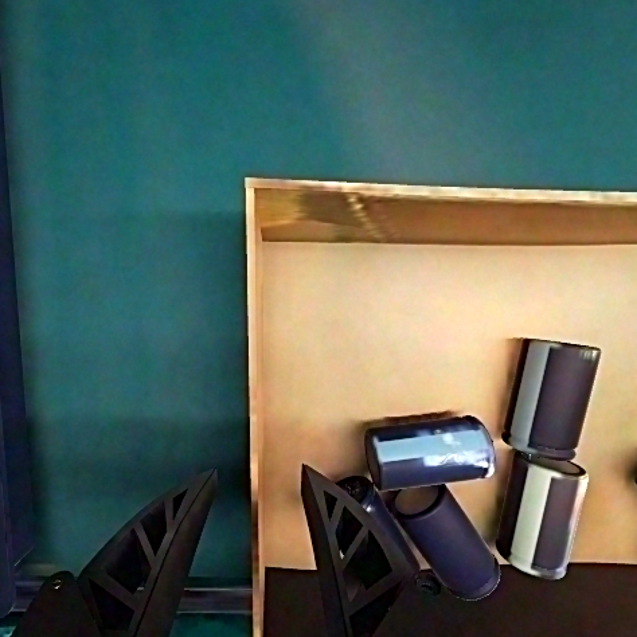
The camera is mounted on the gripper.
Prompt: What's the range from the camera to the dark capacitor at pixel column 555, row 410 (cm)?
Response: Approx. 19.1 cm.

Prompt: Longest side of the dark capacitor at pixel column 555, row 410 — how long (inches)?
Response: Approx. 2.4 in.

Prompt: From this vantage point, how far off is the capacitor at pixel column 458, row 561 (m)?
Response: Approx. 0.201 m.

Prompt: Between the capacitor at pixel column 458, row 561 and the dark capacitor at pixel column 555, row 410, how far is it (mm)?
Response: Approx. 96 mm.

